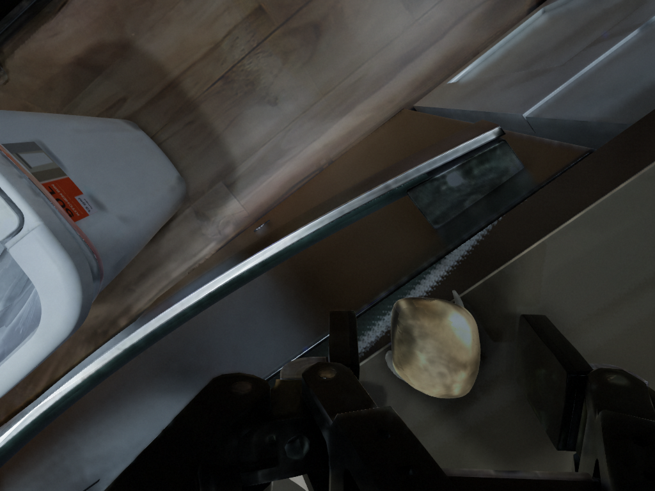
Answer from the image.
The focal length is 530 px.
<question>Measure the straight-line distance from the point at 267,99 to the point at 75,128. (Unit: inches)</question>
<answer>14.6</answer>
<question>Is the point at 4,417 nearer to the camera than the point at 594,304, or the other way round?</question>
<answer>point at 594,304</answer>
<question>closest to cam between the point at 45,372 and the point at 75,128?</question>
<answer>point at 75,128</answer>
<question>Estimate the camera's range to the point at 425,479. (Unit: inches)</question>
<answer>3.2</answer>
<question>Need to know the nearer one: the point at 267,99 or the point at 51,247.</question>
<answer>point at 51,247</answer>
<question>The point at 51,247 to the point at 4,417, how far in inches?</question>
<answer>37.3</answer>
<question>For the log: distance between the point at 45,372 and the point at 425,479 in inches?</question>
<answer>52.7</answer>
